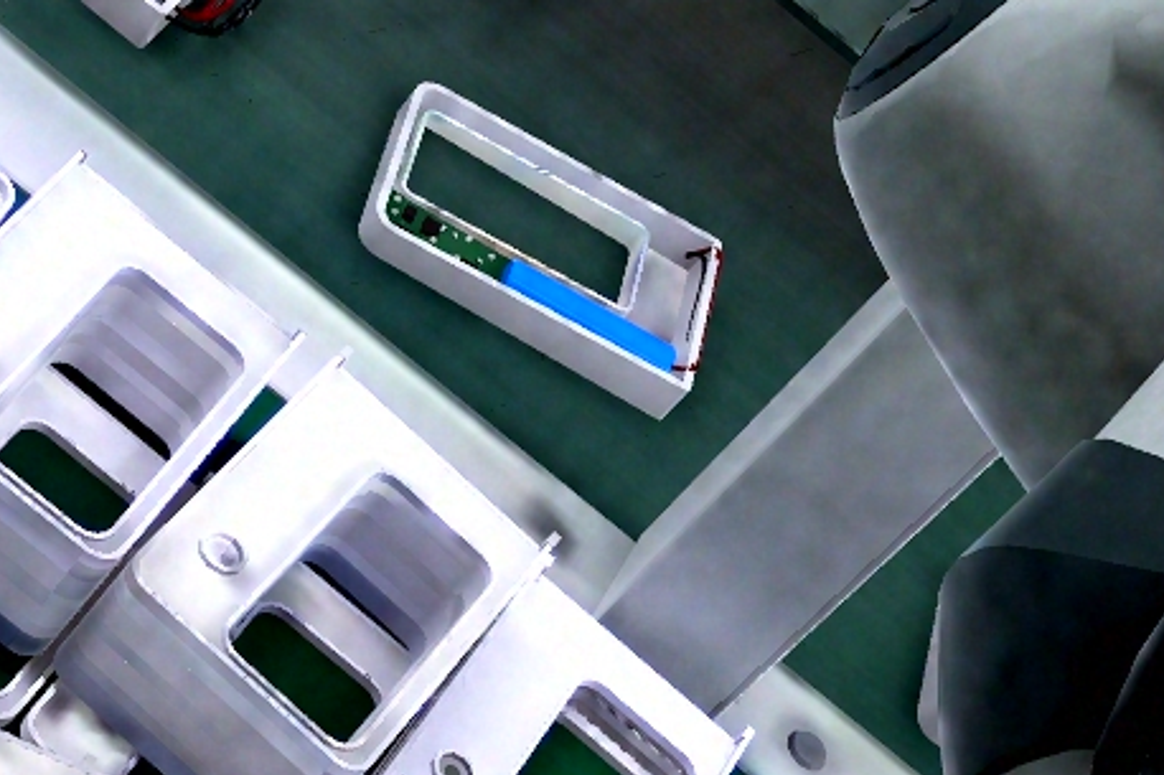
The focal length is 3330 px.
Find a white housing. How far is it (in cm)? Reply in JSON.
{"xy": [662, 339], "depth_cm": 91.0}
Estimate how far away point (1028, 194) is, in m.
0.47
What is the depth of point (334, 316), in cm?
83.8
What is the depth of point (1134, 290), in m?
0.47
